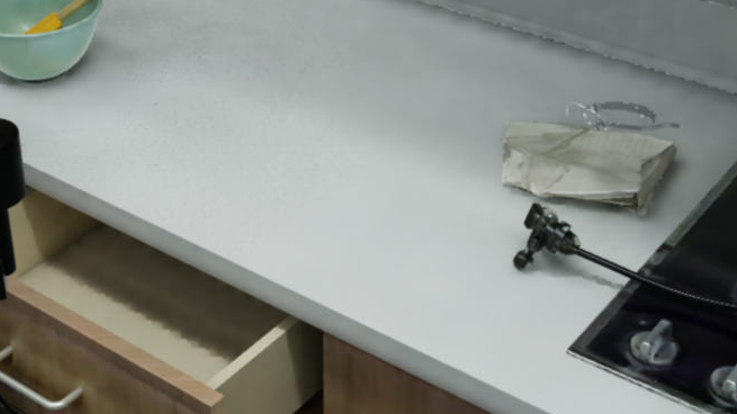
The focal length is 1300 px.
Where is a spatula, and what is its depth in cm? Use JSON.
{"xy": [47, 23], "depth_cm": 158.6}
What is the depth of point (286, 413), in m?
1.295
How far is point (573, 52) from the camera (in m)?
1.619
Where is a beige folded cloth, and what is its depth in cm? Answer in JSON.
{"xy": [545, 154], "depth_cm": 136.8}
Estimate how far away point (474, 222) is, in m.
1.298
